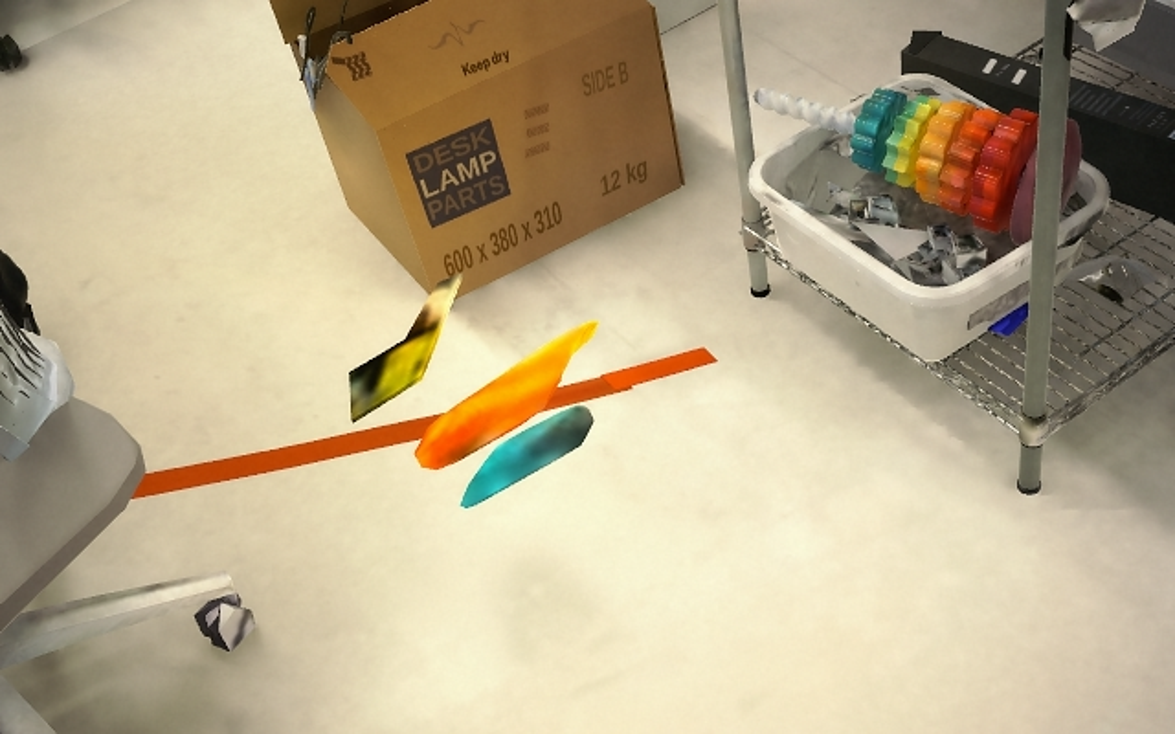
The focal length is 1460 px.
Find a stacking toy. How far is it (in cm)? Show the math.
Location: (940, 133)
Opposite edges: (921, 195), (958, 101)
Size in the image = √((958 - 921)² + (195 - 101)²) = 101 px
Physical size ≈ 12.1 cm
Depth = focal length × physical size / size in the image = 1460 × 12.1 / 101 = 174.9 cm
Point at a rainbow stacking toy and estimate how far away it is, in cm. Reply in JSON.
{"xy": [839, 123], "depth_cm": 179.3}
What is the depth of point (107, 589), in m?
1.88
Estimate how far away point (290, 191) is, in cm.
245.6
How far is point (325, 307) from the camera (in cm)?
222.0
